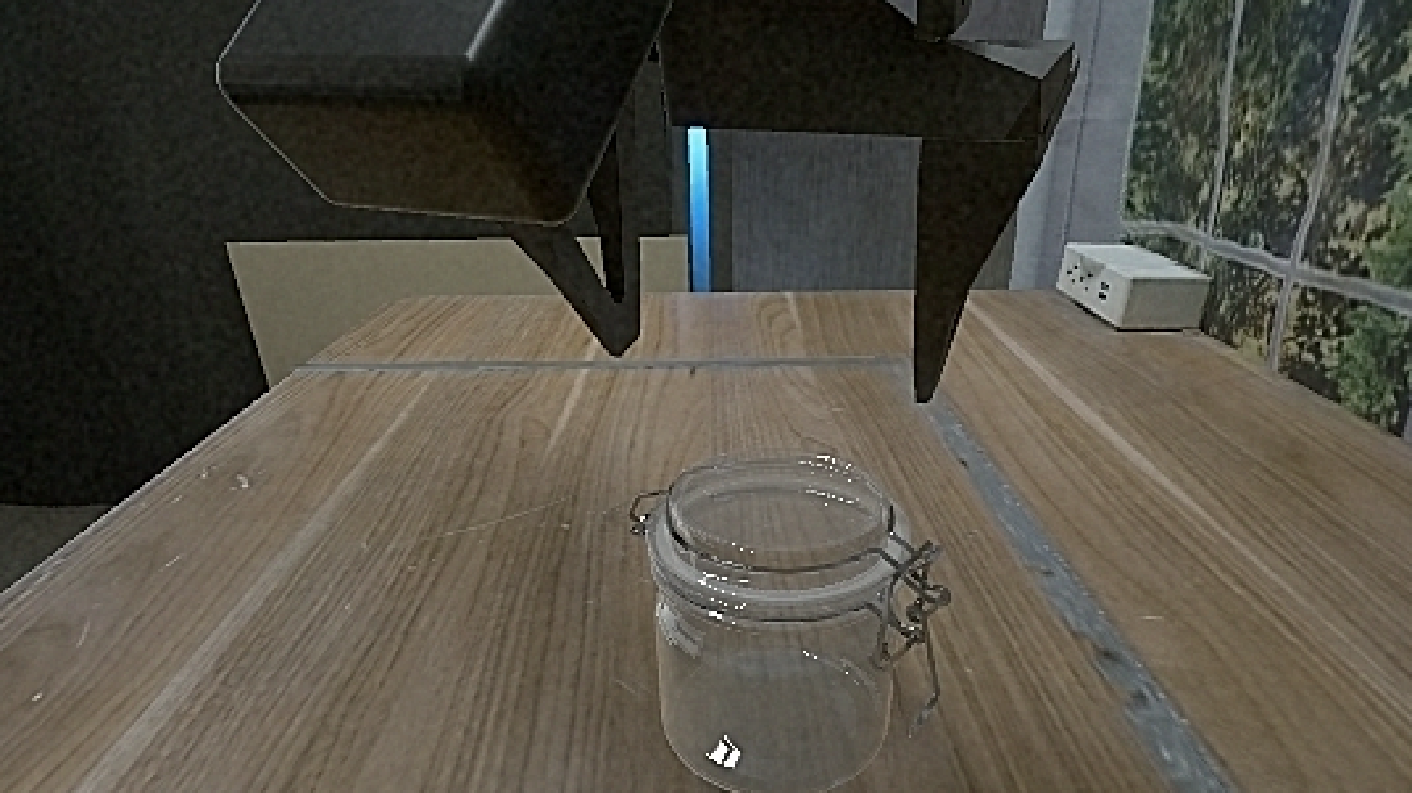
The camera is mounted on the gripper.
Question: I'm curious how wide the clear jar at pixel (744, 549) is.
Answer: Around 3.5 inches.

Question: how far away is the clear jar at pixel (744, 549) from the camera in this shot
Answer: Around 8.4 inches.

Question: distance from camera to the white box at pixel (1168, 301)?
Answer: Around 26.5 inches.

